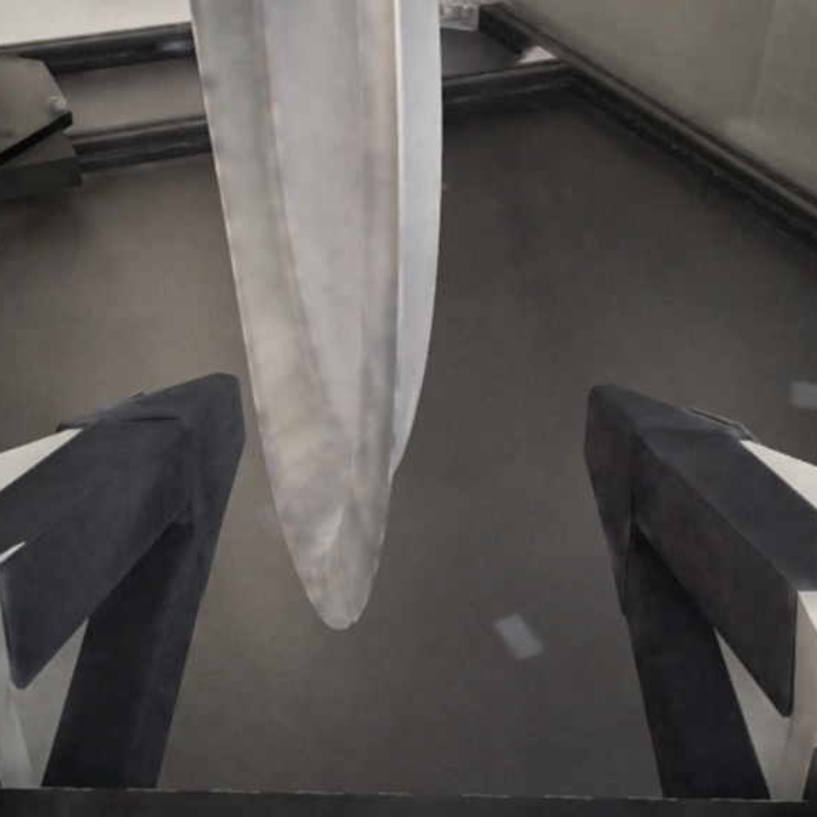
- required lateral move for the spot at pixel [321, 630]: Left
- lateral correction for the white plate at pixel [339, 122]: Left 0.02m
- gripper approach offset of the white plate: 0.12m
